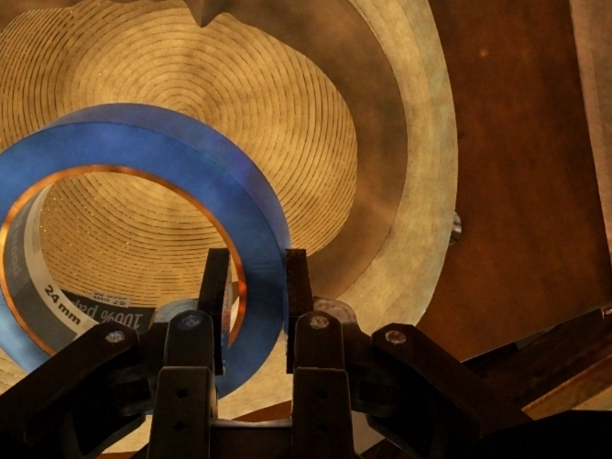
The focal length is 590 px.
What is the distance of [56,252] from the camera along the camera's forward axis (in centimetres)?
30.5

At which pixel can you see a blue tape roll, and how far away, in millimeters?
(252,216), 179 millimeters

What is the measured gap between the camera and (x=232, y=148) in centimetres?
19.1

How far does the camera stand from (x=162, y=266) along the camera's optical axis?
330 millimetres

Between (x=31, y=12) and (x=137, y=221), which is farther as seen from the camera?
(x=137, y=221)

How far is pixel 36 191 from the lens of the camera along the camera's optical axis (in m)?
0.18

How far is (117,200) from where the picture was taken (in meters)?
0.35

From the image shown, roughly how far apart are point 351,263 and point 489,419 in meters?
0.15

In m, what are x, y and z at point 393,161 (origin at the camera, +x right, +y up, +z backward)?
(0.037, 0.029, -0.258)

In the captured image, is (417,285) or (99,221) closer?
(417,285)

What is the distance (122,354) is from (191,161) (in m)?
0.06

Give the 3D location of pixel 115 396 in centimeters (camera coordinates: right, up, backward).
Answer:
(-4.8, -4.2, -14.9)

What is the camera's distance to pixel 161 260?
1.099 feet

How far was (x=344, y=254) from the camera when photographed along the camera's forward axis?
272 mm

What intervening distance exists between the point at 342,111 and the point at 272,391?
147 mm

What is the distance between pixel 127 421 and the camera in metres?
0.15

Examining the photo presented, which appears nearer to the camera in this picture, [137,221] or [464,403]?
[464,403]

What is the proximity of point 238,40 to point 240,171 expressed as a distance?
0.504 ft
